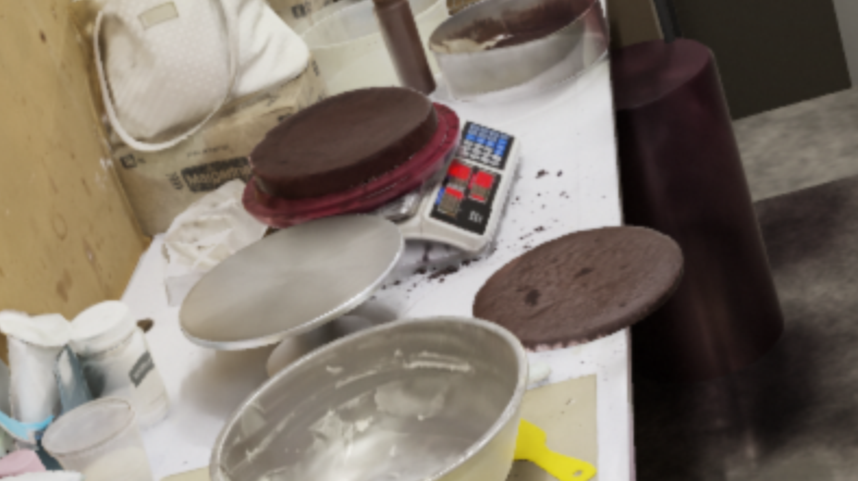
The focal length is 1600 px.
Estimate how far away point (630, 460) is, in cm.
165.3
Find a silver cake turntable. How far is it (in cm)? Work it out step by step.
Position in the image: (258, 305)
Edges: (194, 343), (402, 239)
Size in pixels = sqrt((402 - 194)^2 + (343 - 239)^2) = 233 px
Physical size ≈ 28.9 cm
Depth = focal length * physical size / size in pixels = 1600 * 28.9 / 233 = 198.5 cm
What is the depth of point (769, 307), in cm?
322.6
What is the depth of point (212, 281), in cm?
208.7
